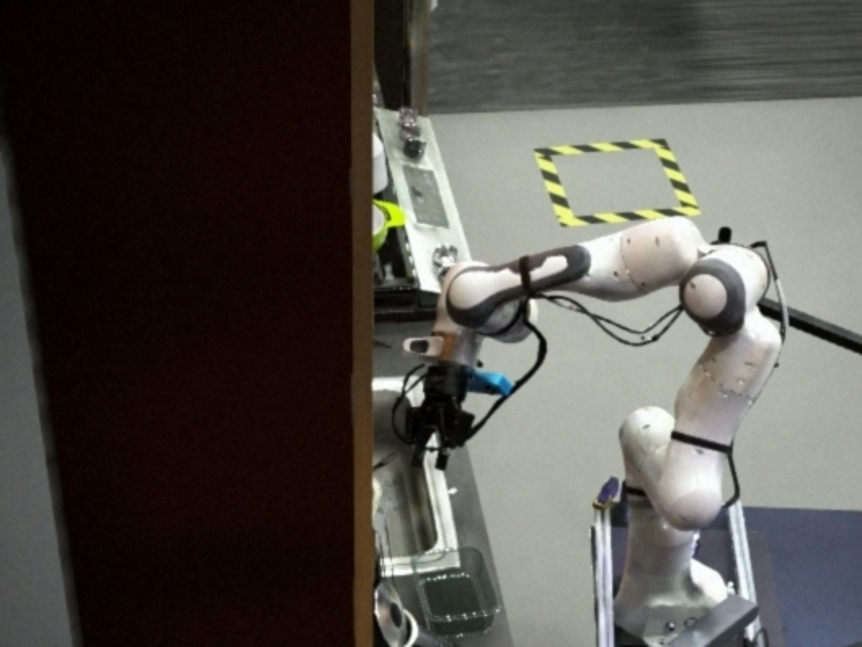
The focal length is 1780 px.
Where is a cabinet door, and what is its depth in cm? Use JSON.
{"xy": [359, 376], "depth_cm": 167.7}
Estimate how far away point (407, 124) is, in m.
4.094
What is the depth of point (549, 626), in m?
4.193
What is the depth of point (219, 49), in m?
1.448
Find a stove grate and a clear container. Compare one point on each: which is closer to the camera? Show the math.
Stove grate: at (407, 278), depth: about 360.8 cm
Clear container: at (443, 572), depth: about 305.8 cm
Depths: 305.8 < 360.8
Closer: clear container
